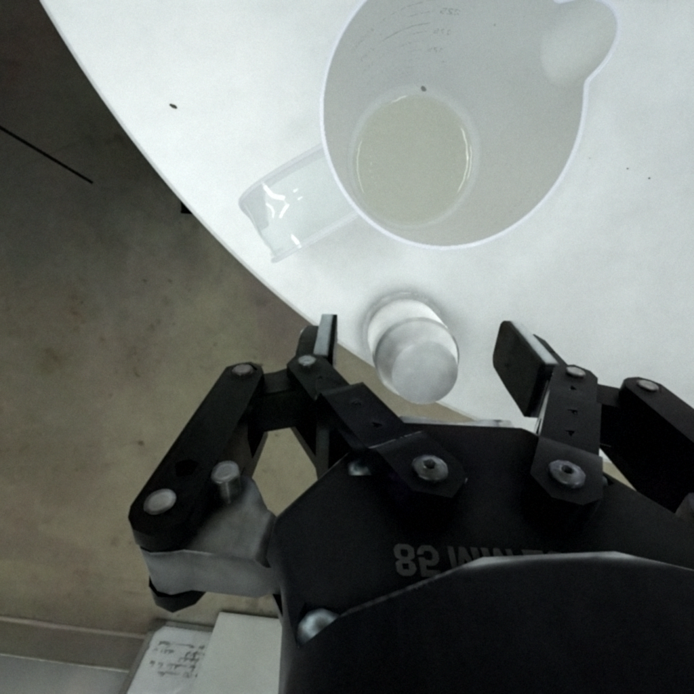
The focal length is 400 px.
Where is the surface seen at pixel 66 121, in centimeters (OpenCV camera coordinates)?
(-60.2, -48.3, 86.2)

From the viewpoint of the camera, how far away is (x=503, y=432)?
9.9 centimetres

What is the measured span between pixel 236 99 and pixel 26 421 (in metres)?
1.194

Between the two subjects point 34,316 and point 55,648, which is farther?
point 55,648

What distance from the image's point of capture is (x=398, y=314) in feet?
0.620

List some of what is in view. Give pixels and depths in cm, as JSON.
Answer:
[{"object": "translucent measuring cup", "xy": [464, 167], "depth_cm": 20.5}, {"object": "white shaker", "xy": [432, 358], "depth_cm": 16.0}]

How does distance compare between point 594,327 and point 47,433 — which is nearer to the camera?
point 594,327

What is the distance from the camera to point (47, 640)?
1.175 metres

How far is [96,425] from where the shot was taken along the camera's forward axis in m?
1.047

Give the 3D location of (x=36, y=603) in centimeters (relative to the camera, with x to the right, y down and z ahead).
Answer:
(-92.8, 76.6, 120.1)

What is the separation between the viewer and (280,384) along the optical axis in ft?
0.393

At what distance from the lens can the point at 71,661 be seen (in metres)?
1.134

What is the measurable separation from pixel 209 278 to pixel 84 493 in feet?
2.316

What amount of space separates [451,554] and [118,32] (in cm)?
25.6

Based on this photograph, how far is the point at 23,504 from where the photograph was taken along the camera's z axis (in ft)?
3.649

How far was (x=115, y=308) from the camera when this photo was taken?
3.169ft

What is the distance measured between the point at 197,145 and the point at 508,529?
0.710ft

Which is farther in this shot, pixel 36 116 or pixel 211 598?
pixel 211 598
